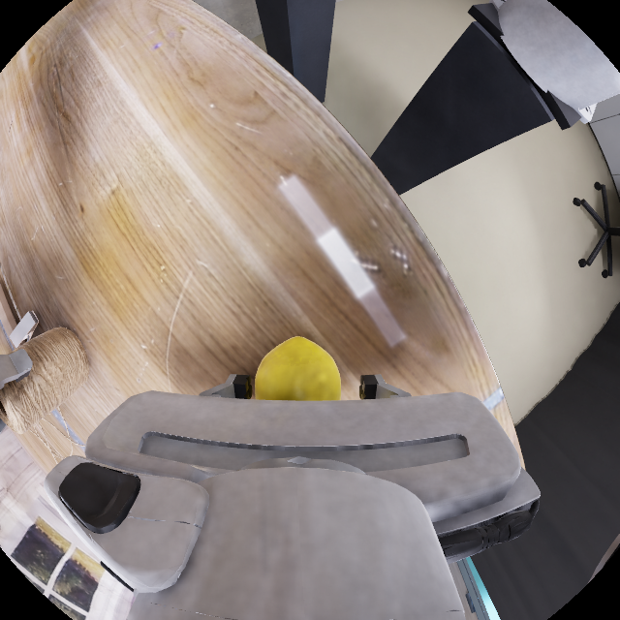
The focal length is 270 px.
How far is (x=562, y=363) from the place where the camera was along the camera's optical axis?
1.173 metres

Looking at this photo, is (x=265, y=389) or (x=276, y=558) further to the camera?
(x=265, y=389)

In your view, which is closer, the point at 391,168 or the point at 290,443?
the point at 290,443

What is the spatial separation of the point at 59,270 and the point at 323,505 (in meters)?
0.305

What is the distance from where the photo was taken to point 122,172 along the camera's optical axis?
17.0 cm

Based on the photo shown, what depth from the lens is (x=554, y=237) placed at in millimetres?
999

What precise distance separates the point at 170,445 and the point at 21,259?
31.8cm

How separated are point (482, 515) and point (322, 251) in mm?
180

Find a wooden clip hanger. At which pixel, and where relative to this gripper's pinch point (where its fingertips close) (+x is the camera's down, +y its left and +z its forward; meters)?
(11, 326), offset (-0.031, 0.376, -0.001)

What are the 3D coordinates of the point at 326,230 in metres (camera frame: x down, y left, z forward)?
(-0.056, -0.012, 0.184)

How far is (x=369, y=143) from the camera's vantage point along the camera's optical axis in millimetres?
932

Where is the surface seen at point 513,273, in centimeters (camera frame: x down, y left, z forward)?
(-17.8, -100.2, 104.9)

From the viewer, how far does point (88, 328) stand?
7.92 inches

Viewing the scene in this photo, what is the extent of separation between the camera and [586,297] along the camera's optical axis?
1.074m

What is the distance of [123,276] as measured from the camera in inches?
7.49

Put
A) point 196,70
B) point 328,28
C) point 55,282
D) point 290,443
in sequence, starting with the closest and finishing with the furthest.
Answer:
point 290,443 < point 196,70 < point 55,282 < point 328,28

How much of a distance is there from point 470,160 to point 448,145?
33.29 inches

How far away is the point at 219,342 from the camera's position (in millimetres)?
203
